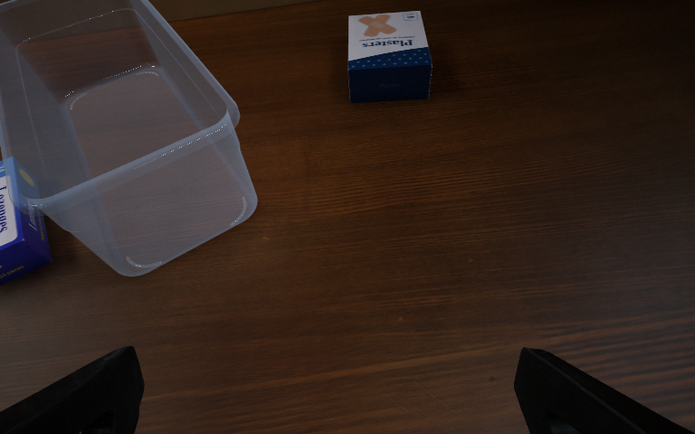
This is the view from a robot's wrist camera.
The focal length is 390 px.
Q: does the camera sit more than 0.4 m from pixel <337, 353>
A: No.
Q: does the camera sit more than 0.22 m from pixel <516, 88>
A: Yes.
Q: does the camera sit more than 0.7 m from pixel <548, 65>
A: No.
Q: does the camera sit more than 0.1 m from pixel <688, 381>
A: Yes.
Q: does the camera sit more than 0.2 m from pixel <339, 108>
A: Yes.
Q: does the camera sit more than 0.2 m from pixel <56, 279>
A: Yes.
